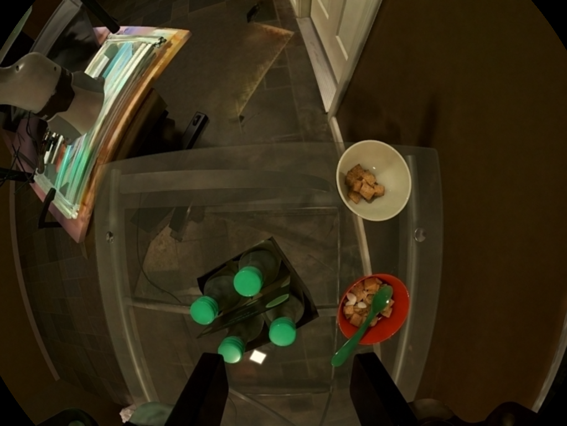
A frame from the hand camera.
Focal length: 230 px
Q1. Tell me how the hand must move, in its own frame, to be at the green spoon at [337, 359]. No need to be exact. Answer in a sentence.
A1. The gripper should go 8 centimetres right, 17 centimetres down and 21 centimetres forward.

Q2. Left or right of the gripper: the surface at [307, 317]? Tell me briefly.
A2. Pretty sure it's right.

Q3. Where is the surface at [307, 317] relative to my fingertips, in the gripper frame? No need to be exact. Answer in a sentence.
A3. The gripper should go 3 centimetres right, 8 centimetres down and 18 centimetres forward.

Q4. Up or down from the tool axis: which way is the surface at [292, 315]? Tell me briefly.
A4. The gripper should go down.

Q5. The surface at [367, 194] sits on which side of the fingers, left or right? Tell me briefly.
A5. Right, as far as I can tell.

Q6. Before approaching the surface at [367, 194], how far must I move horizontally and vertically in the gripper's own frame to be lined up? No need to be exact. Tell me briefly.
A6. Shift 13 centimetres right and 7 centimetres up.

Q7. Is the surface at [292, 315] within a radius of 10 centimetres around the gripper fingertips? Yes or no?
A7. no

